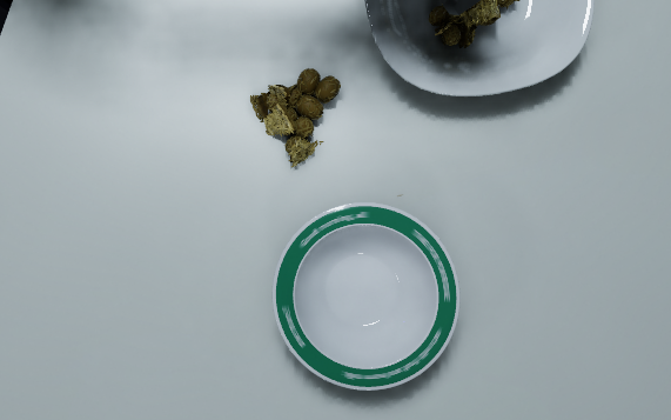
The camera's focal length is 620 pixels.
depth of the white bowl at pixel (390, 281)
61.7 centimeters.
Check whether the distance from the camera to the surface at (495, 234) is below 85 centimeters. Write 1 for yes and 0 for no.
1
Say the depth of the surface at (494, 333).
62.6 centimeters.
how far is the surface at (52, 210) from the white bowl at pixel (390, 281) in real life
34.6 centimeters.
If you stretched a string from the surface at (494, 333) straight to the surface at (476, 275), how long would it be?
5.7 centimeters.
